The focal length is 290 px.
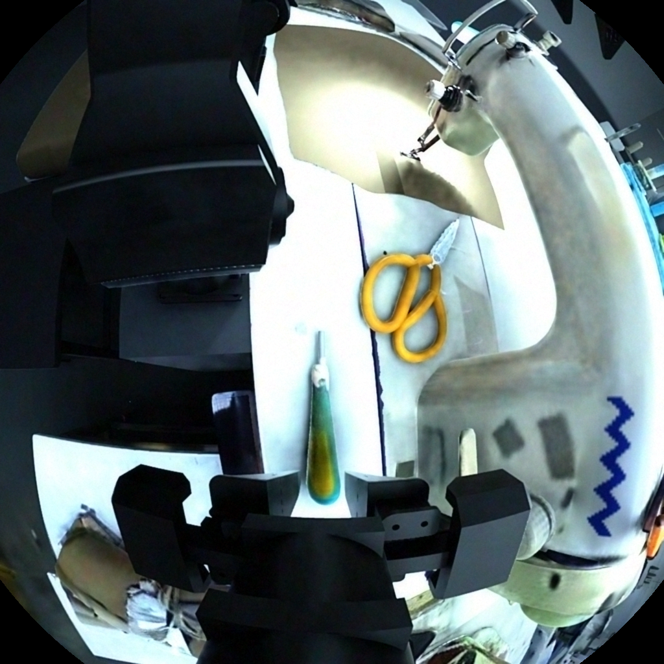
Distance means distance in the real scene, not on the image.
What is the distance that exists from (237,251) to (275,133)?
0.815ft

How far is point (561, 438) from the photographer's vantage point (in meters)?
0.12

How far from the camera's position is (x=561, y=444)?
122 mm

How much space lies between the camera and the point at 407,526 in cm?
9.3

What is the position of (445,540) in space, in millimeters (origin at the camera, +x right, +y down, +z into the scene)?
(49, 90, 93)

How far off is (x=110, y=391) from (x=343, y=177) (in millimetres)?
926

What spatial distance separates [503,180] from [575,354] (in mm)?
415

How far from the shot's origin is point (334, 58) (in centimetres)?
30.7

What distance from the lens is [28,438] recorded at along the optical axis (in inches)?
21.56

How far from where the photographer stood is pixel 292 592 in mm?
49

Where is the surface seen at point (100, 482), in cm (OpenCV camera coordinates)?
(-42.3, 27.5, 34.6)

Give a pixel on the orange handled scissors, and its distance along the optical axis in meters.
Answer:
(409,290), 0.255 meters

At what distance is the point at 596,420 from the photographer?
10.3cm

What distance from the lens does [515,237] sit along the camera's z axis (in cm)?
36.4

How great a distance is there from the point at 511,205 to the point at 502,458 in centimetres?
41.5

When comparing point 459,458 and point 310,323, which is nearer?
point 459,458

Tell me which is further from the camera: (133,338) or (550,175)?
(133,338)

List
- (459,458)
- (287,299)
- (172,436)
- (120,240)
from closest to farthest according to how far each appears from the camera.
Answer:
(120,240) → (459,458) → (287,299) → (172,436)
